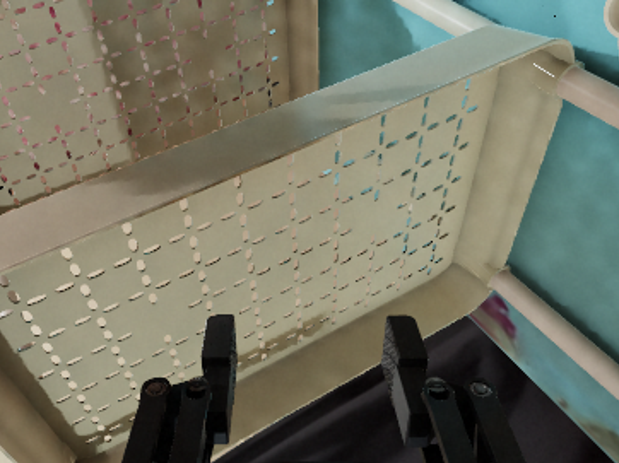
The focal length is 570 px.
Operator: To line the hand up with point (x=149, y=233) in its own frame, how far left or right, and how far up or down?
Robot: left 7.9 cm / down 4.7 cm
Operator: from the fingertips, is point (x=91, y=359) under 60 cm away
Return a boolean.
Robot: true
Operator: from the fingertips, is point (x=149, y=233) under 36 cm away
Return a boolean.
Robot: true
